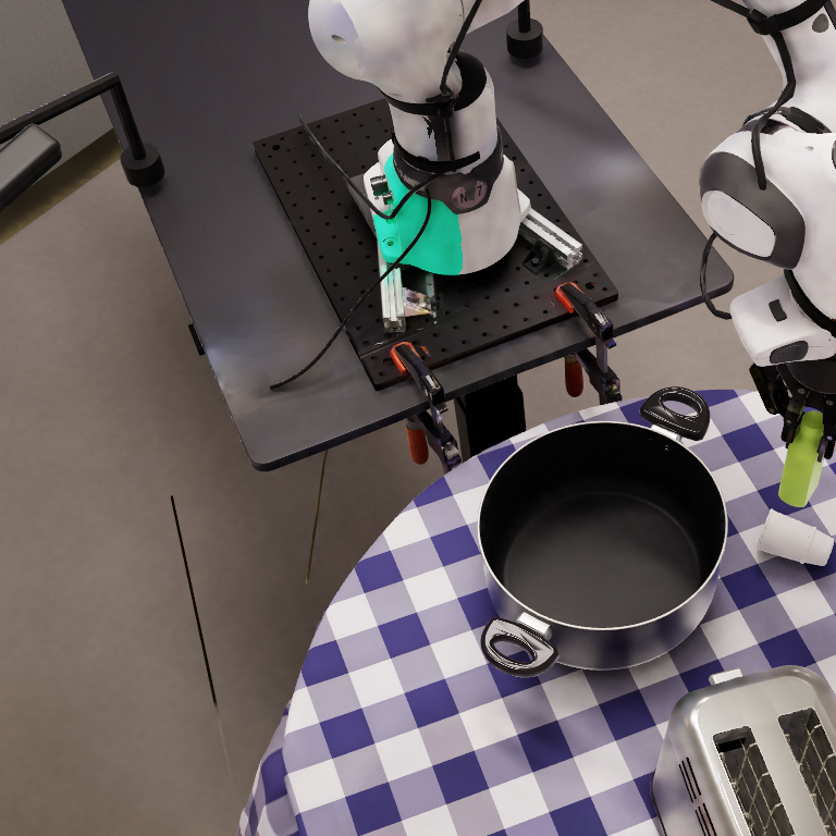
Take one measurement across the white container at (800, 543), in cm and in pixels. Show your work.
Real size: about 7.1 cm
Endpoints: (763, 529), (829, 555)
Size in pixels = sqrt((829 - 763)^2 + (555 - 529)^2) = 71 px
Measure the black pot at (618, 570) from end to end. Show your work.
Real size: about 25.1 cm
Endpoints: (479, 542), (728, 520)
Size in pixels = sqrt((728 - 479)^2 + (542 - 520)^2) = 250 px
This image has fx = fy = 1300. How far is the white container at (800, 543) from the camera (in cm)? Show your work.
Distance = focal length * real size / size in pixels = 1300 * 7.1 / 71 = 130.0 cm
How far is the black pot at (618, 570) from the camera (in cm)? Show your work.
Distance = focal length * real size / size in pixels = 1300 * 25.1 / 250 = 130.5 cm
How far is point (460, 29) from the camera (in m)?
1.21
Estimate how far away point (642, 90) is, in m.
3.04
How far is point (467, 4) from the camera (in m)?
1.24
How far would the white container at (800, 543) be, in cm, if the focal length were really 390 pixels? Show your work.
Distance = focal length * real size / size in pixels = 390 * 7.1 / 71 = 39.0 cm
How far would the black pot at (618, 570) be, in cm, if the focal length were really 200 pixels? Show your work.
Distance = focal length * real size / size in pixels = 200 * 25.1 / 250 = 20.1 cm
